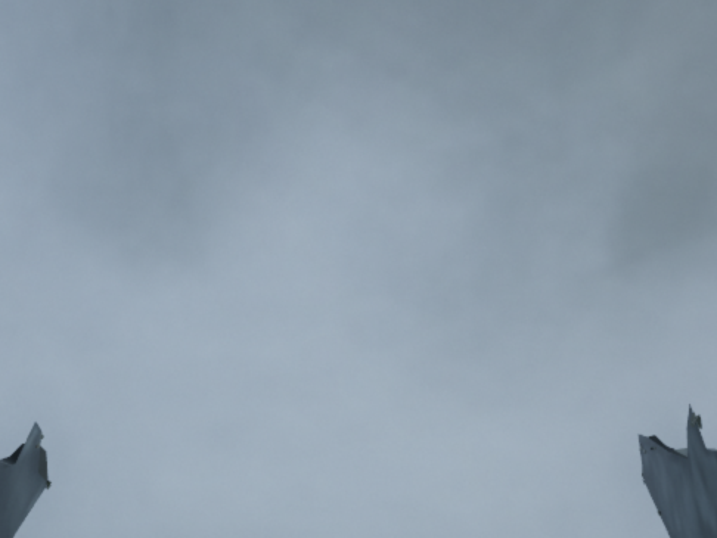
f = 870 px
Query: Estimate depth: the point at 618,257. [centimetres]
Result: around 15 centimetres
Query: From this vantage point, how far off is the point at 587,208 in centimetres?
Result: around 14 centimetres
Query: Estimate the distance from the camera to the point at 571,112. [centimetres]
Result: around 14 centimetres
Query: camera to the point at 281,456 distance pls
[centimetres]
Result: around 16 centimetres
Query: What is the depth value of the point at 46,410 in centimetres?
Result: around 16 centimetres
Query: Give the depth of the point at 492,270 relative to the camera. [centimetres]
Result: around 15 centimetres
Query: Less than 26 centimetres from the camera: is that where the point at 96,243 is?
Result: yes
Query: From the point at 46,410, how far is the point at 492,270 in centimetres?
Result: around 8 centimetres
